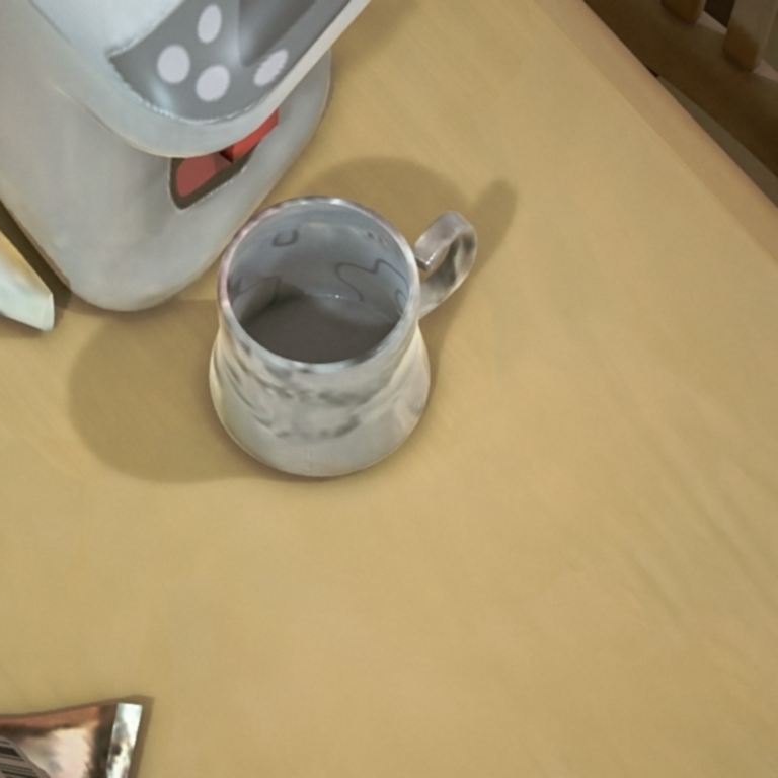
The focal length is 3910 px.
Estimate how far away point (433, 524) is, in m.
1.885
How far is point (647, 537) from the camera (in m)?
1.879
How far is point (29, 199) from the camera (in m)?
1.920
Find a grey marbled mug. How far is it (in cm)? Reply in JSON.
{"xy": [325, 379], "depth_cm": 181.5}
